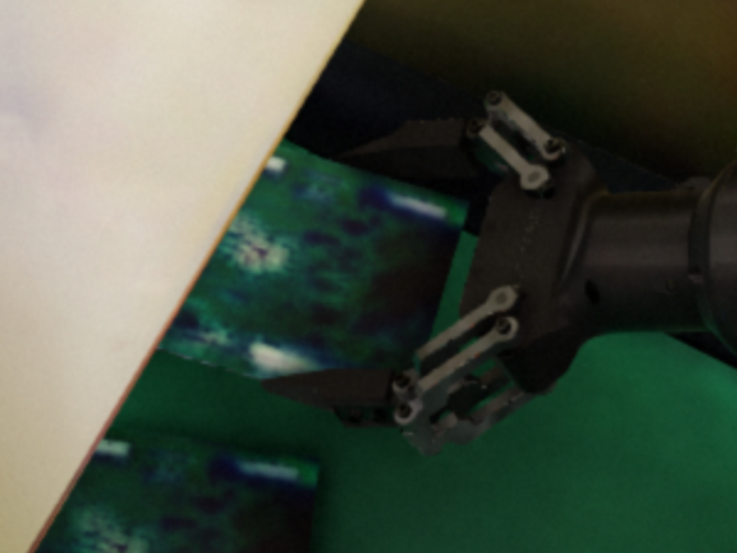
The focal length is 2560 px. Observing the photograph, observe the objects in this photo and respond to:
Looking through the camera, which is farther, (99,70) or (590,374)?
(590,374)

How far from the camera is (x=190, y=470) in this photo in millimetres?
971

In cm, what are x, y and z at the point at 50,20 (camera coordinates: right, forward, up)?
(-7.5, 60.5, 6.1)

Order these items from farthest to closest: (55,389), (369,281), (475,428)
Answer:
1. (369,281)
2. (475,428)
3. (55,389)

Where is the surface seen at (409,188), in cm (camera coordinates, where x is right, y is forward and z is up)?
(1.6, 98.8, 3.4)

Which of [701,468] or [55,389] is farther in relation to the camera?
[701,468]

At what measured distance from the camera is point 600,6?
38.43 inches

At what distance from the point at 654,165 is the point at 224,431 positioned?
0.712 feet

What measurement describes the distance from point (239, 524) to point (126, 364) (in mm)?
401

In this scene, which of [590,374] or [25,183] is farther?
[590,374]

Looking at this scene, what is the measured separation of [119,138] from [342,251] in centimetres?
38.2

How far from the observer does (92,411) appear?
0.565 metres

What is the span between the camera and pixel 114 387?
1.862 feet

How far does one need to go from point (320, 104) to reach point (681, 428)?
0.643 ft

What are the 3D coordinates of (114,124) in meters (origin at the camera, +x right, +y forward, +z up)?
(-0.059, 0.595, 0.035)

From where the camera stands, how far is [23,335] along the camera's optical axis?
1.873 ft

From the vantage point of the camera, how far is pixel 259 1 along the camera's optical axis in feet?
2.005

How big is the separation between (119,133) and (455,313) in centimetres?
44.6

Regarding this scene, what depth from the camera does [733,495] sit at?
100.7cm

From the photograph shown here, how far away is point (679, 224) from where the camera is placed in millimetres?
870

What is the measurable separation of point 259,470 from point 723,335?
0.668 ft

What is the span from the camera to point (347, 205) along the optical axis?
981 millimetres

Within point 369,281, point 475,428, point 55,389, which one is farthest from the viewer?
point 369,281
